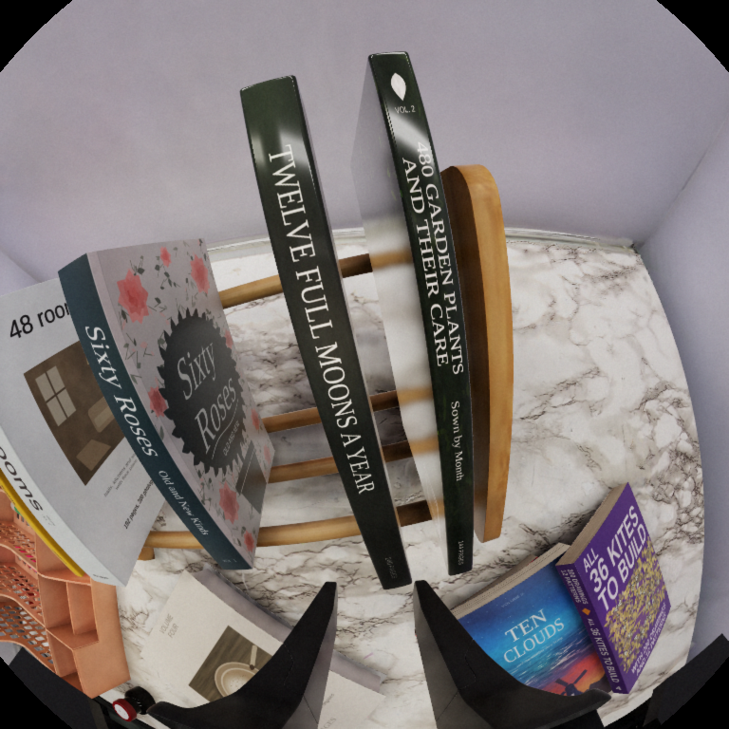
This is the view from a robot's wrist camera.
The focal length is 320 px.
The camera is separated from the black book at 284,144 by 6.6 centimeters.
The camera is separated from pixel 49,381 by 13.8 centimeters.
The camera is separated from pixel 602,96 by 18.7 centimeters.
The camera is separated from pixel 144,495 by 20.9 centimeters.
The camera is separated from pixel 303,143 by 6.7 centimeters.
The camera is separated from the purple book at 624,601 by 16.6 centimeters.
From the lens, pixel 599,293 is about 34.3 centimeters away.
